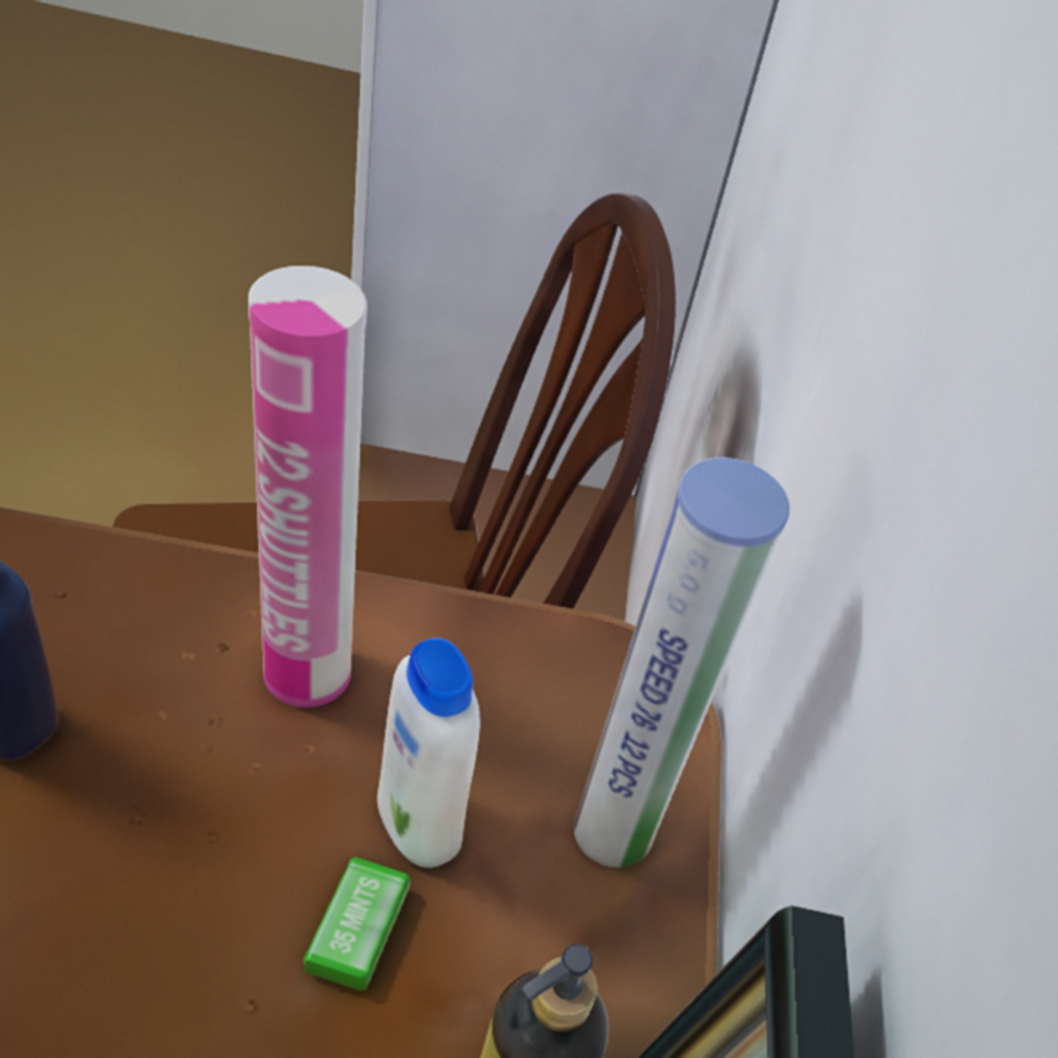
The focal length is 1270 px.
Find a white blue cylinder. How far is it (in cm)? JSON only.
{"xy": [709, 581], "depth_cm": 75.3}
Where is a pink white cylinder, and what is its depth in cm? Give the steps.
Location: (297, 435)
Opposite edges: (257, 515), (356, 515)
Size in the image = 356 - 257 = 99 px
True size ≈ 6.9 cm
Depth = focal length · true size / size in the image = 1270 · 6.9 / 99 = 88.5 cm
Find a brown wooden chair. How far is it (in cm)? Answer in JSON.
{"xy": [413, 551], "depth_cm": 162.9}
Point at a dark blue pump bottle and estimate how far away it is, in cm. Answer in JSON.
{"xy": [3, 634], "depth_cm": 86.1}
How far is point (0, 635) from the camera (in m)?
0.859
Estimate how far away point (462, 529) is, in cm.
167.0
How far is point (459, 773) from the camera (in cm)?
89.3
